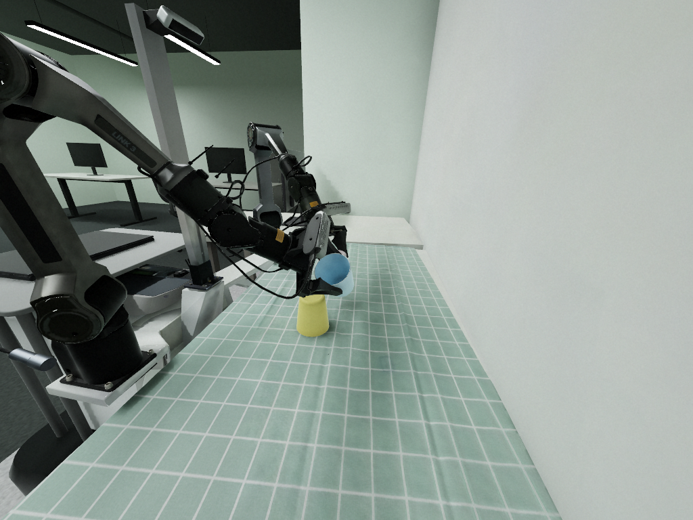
The image puts the yellow cup @ (315, 321) at a depth of 52.2 cm.
Along the camera's viewing axis, the laptop @ (101, 246) is 71.8 cm out.
Along the optical axis, the point at (384, 246) is offset behind the point at (114, 455) by 80.4 cm.
Ranking the point at (390, 127) and the point at (216, 227) by depth, the farther comes out as the point at (390, 127).
Of the two, the point at (384, 501) and the point at (445, 330), the one nearest the camera is the point at (384, 501).
Relative to the camera, the point at (181, 141) sits at a depth of 54.9 cm.
